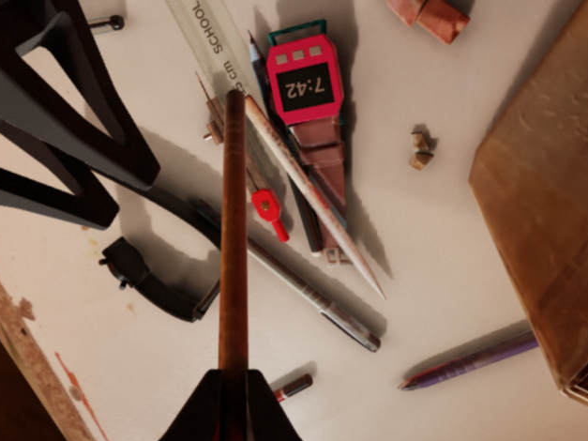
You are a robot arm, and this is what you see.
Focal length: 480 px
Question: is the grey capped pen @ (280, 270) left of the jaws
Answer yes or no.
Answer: No.

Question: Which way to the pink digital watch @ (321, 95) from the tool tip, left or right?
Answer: Confirmed: right.

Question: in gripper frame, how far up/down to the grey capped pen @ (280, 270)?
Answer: For the arm to point straight at the grey capped pen @ (280, 270), its up/down shift in the end effector's frame is 0.068 meters down.

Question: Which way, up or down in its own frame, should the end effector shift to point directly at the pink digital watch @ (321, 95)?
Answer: It's up in the gripper's frame.

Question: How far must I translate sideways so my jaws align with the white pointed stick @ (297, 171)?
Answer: 0.034 meters right, roughly.

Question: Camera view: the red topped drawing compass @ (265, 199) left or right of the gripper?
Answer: Hmm, right.

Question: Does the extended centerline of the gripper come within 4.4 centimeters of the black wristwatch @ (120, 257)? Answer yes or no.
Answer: No.

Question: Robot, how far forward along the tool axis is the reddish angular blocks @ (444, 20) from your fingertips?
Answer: Close to 0.157 meters.

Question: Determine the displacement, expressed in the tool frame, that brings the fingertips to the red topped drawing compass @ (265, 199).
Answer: Go 0.016 meters right, 0.021 meters down and 0.184 meters forward.

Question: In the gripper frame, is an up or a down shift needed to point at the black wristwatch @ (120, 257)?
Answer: Move the gripper down.

